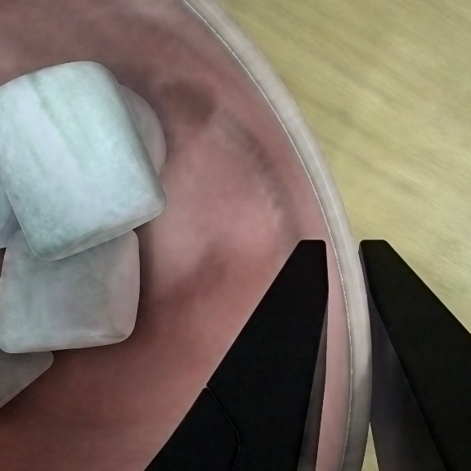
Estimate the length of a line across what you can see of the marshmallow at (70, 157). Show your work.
Actual size ~ 3.3 cm
Opposite edges: (34, 71), (106, 241)
Size in the image = sqrt((106 - 34)**2 + (241 - 71)**2) = 185 px
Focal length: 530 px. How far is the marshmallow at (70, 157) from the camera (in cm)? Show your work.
Depth = focal length * actual size / size in the image = 530 * 3.3 / 185 = 9.5 cm
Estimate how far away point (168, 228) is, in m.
0.144
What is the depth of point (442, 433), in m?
0.048
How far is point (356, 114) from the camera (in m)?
0.198
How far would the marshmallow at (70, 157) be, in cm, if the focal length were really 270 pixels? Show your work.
Depth = focal length * actual size / size in the image = 270 * 3.3 / 185 = 4.8 cm
